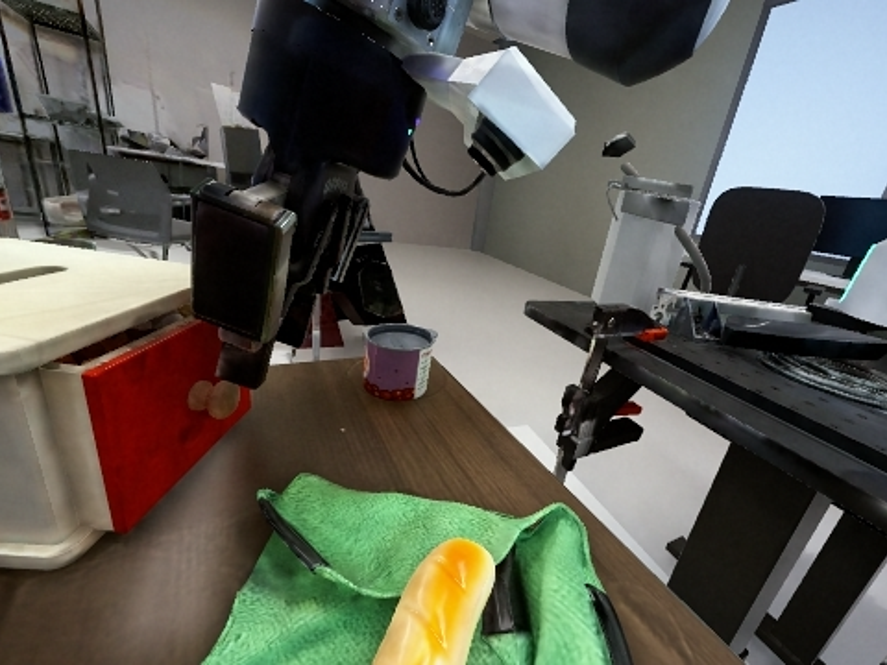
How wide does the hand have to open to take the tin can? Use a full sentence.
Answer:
Measured across, the tin can comes to 6.0 cm.
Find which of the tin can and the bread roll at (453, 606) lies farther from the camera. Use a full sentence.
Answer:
Comparing the bread roll at (453, 606) and the tin can, the more distant object is the tin can.
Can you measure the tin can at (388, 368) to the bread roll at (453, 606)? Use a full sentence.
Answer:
Measured point to point, the tin can at (388, 368) and the bread roll at (453, 606) are 21.6 cm apart.
